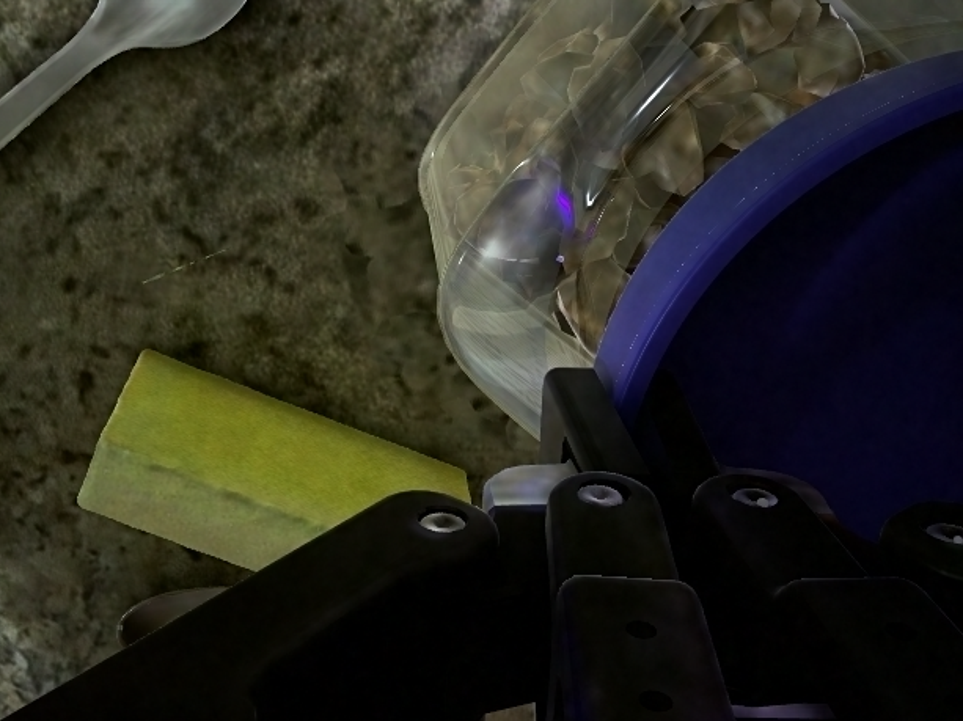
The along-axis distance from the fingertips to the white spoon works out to 7.1 inches.
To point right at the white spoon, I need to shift 3.3 inches left and 1.7 inches up.
